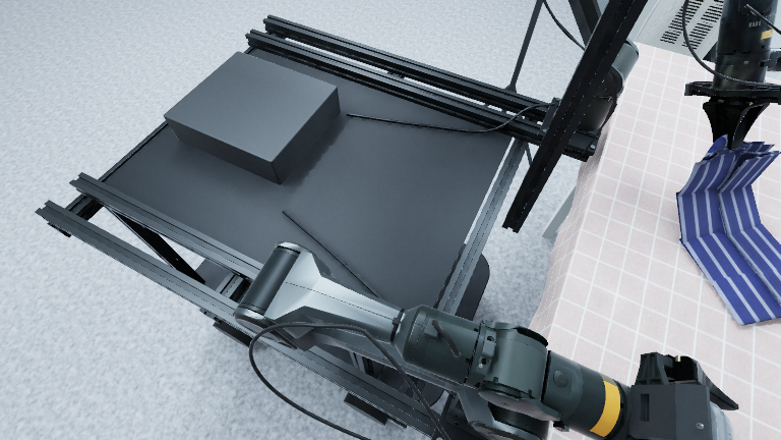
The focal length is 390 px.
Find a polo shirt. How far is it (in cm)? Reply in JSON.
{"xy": [722, 225], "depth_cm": 66.0}
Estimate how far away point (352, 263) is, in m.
0.663
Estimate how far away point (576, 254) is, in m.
0.655
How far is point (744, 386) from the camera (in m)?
0.545
